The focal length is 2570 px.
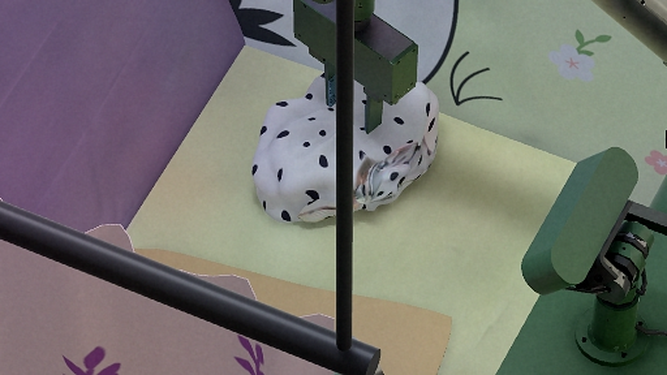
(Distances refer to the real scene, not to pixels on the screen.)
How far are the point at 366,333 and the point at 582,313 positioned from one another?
55.5 centimetres

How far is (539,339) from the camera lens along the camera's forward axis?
237.7 centimetres

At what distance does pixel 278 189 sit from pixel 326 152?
0.232 feet

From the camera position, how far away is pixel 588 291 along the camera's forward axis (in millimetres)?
2269

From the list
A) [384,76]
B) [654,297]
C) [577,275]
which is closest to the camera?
[577,275]

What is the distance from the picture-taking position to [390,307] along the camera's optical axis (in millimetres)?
2936

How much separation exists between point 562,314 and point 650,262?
10.7cm

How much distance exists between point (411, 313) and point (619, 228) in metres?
0.66

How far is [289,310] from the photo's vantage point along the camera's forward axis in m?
2.93

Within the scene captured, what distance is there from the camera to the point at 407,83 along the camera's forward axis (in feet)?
9.51

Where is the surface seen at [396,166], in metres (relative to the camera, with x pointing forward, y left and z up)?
(2.990, -0.074, 0.025)

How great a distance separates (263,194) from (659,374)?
77.1 cm

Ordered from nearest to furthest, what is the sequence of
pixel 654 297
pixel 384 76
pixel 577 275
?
pixel 577 275, pixel 654 297, pixel 384 76

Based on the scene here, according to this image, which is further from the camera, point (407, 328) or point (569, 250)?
point (407, 328)

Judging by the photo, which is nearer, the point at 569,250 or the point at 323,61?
the point at 569,250

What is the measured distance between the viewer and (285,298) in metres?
2.94

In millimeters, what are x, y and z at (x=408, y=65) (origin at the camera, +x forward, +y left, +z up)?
(2876, -84, 136)

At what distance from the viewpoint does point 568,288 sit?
7.436ft

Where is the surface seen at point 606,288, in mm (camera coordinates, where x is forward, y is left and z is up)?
(2270, -241, -89)

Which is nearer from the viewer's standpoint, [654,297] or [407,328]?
[654,297]

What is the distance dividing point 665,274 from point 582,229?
0.21 meters

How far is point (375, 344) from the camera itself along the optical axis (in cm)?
290.3

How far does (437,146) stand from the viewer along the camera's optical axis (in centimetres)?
307.0
